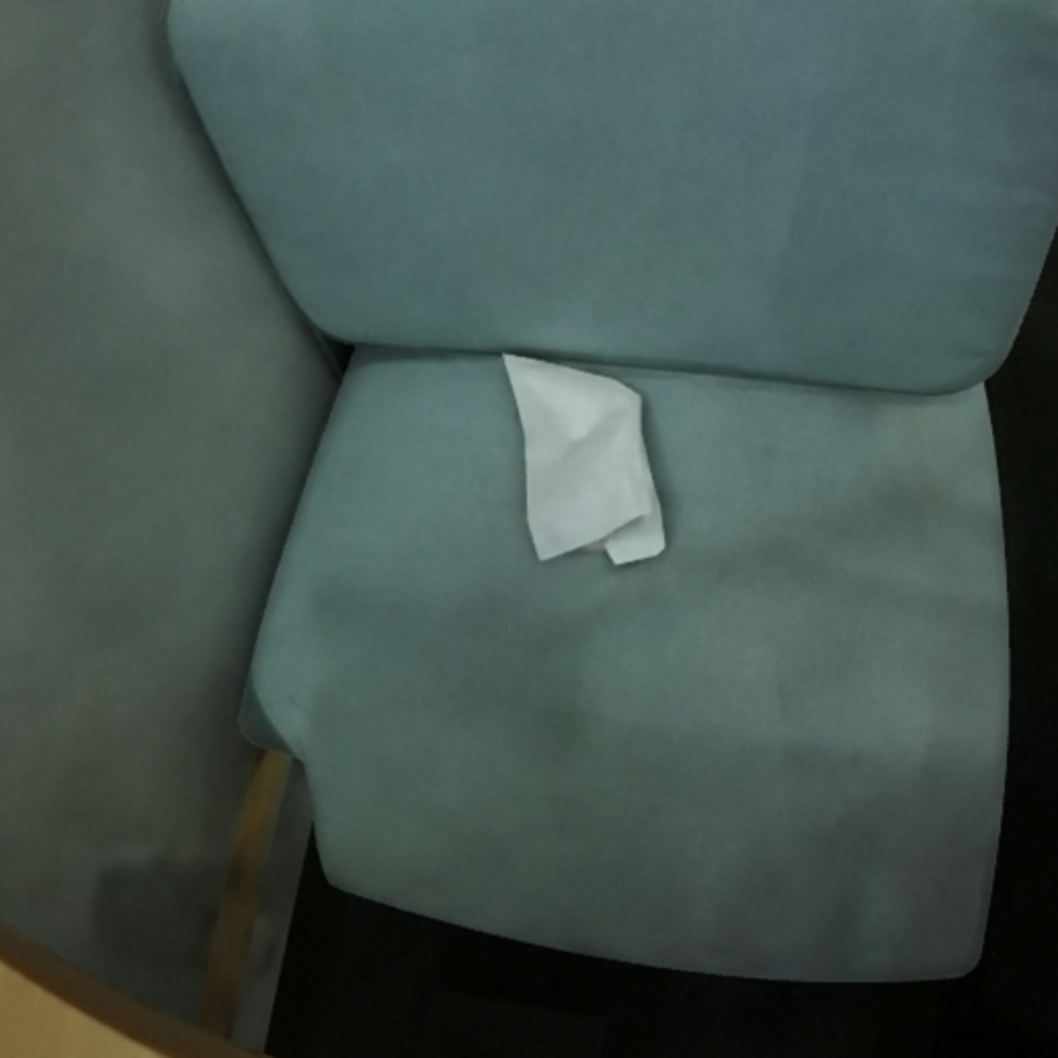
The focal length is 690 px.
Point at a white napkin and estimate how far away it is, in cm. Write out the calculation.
Location: (597, 484)
Endpoints: (527, 463), (643, 446)
Apparent span = √((643 − 527)² + (463 − 446)²) = 117 px
Real span ≈ 9.2 cm
Depth = focal length × real span ÷ apparent span = 690 × 9.2 ÷ 117 = 54.3 cm
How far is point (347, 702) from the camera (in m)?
0.496
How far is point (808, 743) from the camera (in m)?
0.410
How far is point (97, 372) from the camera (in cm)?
39.5
